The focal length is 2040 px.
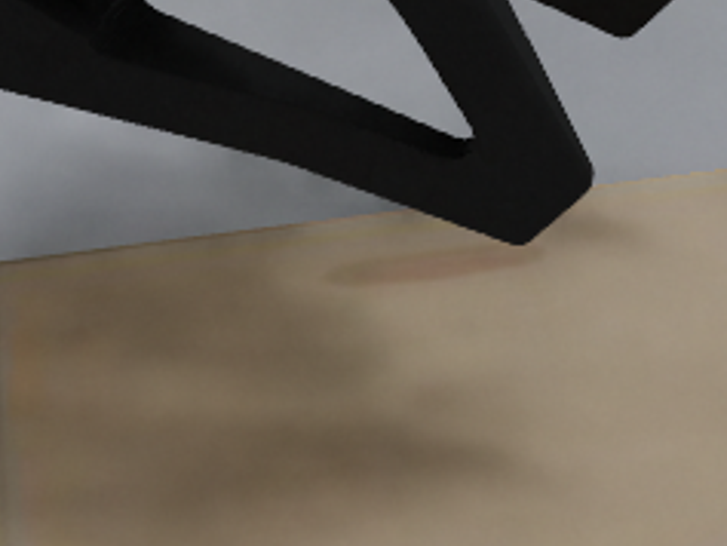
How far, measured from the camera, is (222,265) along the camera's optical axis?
0.326 meters

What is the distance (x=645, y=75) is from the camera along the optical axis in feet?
1.254

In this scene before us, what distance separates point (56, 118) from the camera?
379 mm

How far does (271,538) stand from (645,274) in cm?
8.5

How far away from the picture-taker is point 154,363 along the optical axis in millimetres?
301

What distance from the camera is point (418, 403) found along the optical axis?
288mm

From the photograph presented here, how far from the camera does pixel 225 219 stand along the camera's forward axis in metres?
0.342

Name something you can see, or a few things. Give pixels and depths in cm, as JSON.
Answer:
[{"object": "tan rectangular card", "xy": [461, 418], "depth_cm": 28.4}]

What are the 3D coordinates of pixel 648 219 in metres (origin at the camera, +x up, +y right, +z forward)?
(0.009, 0.046, 0.332)

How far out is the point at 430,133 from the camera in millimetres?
260

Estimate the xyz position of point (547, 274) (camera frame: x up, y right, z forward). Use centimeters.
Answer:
(0.0, 2.9, 31.8)

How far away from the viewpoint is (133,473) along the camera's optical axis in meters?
0.276
